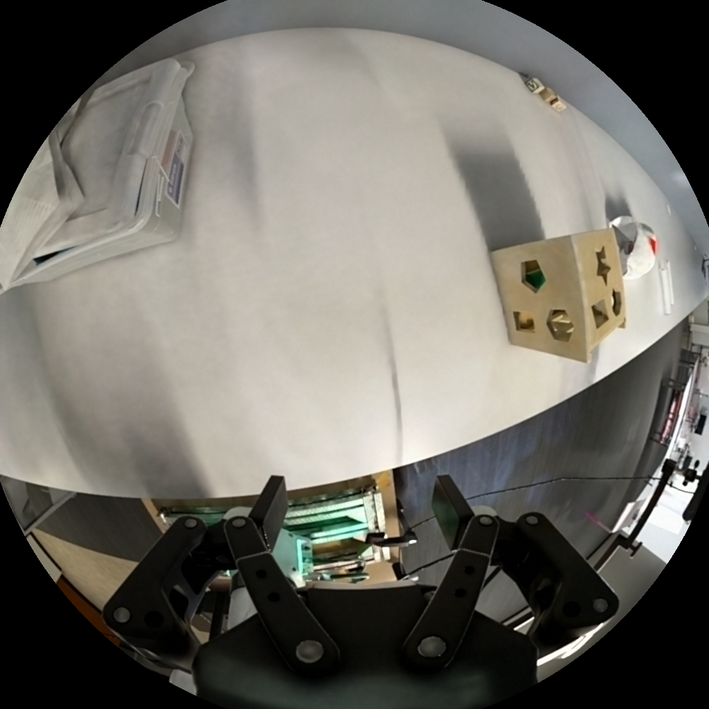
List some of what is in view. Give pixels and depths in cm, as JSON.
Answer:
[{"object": "clear plastic box", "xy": [176, 128], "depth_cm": 15.1}, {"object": "white bag", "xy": [630, 255], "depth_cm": 31.8}, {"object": "wooden shape sorter", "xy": [594, 273], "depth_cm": 18.9}]

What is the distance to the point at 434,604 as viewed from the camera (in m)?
0.040

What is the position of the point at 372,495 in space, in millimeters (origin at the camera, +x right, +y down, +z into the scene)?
(35, 280, 463)

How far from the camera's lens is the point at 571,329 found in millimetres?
269

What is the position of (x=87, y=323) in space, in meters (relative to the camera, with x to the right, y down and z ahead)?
(-0.372, -0.043, 0.222)

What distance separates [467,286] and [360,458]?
10.56 inches

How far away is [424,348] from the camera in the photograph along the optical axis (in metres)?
0.316

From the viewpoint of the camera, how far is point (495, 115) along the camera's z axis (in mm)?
270

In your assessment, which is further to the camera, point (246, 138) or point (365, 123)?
point (365, 123)

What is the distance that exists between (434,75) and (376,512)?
843 mm

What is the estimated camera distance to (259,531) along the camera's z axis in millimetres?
80

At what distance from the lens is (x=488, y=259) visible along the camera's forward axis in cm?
31.1

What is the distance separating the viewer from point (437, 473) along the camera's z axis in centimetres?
166.4

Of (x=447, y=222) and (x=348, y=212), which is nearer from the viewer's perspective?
(x=348, y=212)

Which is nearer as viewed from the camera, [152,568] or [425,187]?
[152,568]

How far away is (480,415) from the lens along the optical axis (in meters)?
0.353

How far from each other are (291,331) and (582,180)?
0.694 meters

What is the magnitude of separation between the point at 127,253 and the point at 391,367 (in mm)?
373
